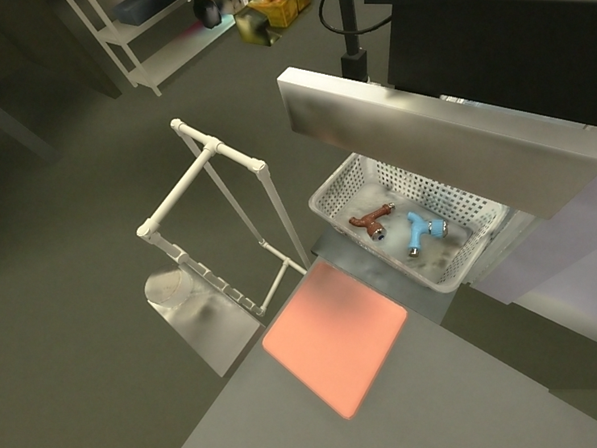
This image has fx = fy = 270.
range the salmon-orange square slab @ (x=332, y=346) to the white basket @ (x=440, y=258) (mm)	324
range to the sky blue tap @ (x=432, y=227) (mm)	577
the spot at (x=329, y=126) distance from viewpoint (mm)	343
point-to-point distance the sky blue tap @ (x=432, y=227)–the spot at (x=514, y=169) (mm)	357
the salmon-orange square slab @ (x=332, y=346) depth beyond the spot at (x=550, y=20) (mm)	227
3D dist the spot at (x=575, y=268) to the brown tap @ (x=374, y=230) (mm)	321
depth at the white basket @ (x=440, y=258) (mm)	576
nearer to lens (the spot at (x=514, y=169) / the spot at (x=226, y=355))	spot at (x=514, y=169)
